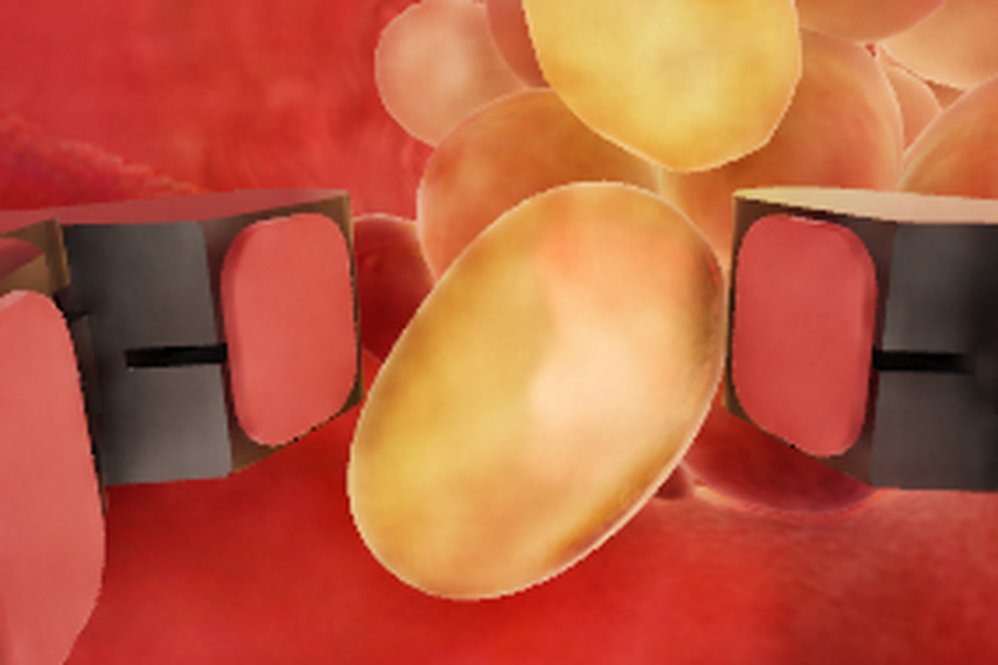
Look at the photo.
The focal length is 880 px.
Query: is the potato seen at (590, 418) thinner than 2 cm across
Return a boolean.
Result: False
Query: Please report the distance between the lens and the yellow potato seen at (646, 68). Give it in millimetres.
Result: 162
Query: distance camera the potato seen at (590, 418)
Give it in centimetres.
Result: 14.4
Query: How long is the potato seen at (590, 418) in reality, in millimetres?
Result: 83
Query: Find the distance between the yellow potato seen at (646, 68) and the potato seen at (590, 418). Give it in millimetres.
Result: 67
